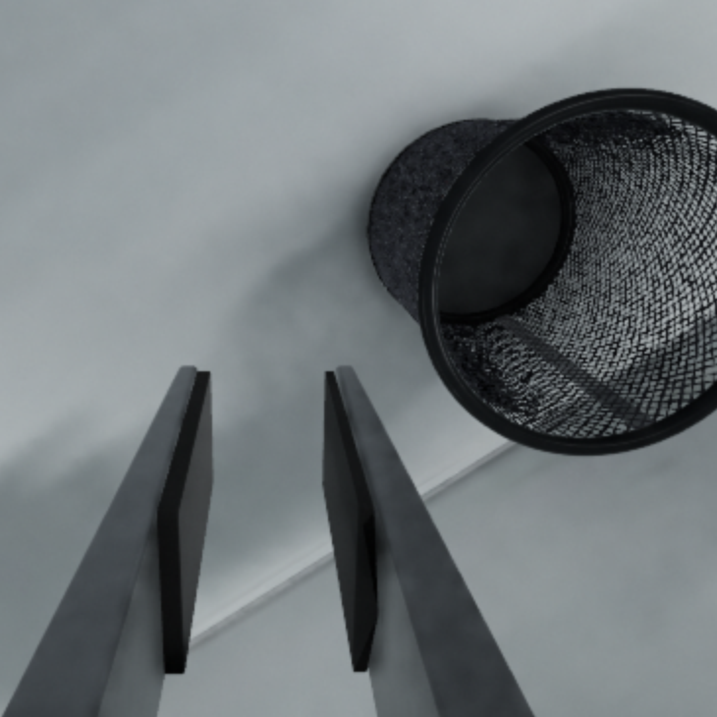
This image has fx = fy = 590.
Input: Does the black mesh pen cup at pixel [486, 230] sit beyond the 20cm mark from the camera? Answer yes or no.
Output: Yes.
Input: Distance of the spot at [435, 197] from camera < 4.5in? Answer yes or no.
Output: No.
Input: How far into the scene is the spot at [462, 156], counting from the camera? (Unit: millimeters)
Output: About 169mm.
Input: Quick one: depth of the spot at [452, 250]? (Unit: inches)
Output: About 9.8in.
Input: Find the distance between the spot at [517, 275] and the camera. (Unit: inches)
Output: About 10.1in.
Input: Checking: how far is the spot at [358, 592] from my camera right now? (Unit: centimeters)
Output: About 9.3cm.
